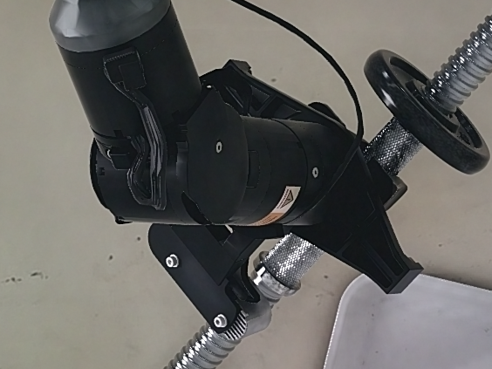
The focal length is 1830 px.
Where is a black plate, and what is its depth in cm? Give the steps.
Pixel: (462, 136)
Endpoints: (370, 55), (484, 169)
Apparent span = sqrt((484 - 370)**2 + (169 - 55)**2) = 161 px
Actual span ~ 9.3 cm
Depth = focal length * actual span / apparent span = 1830 * 9.3 / 161 = 105.7 cm
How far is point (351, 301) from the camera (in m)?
1.185
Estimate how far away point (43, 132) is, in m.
1.215
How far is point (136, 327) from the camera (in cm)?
120.6
